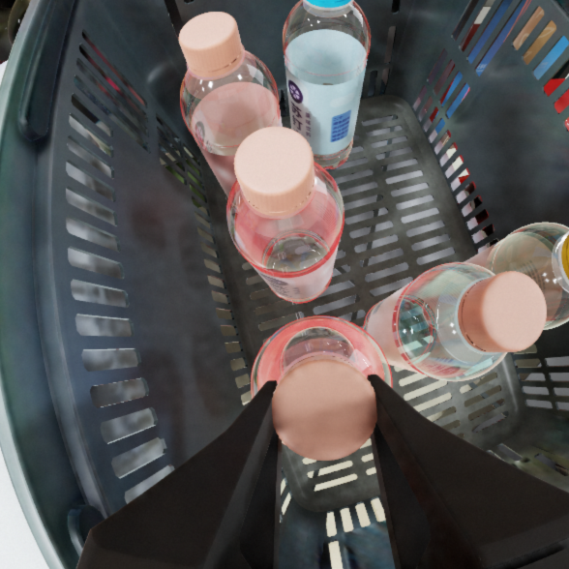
please estimate depth for the shopping basket at (48, 490)
A rough figure will do. -> 0.09 m.
Which object has the greater depth, the blue capped bottle at (328, 102) or the pink capped bottle at (404, 323)? -> The blue capped bottle.
what is distance between the surface at (383, 140) and the surface at (406, 167)
A rough figure will do. -> 0.04 m.
From the camera's viewpoint, is the surface at (318, 366) closer in than the surface at (66, 12)? -> Yes.
In this image, which is closer: the surface at (310, 451) or the surface at (406, 167)? -> The surface at (310, 451).
